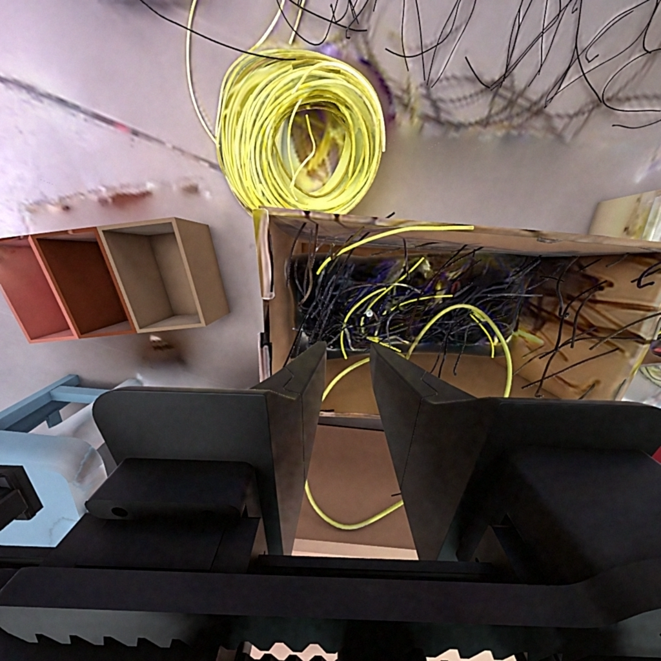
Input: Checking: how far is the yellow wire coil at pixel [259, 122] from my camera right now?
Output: 31.4 cm.
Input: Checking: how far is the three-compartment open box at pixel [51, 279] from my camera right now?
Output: 37.2 cm.
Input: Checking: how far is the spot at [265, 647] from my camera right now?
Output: 2.7 cm.
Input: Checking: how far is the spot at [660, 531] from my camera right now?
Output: 2.8 cm.
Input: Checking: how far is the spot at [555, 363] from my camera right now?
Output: 31.6 cm.
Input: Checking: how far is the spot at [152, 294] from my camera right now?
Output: 43.1 cm.
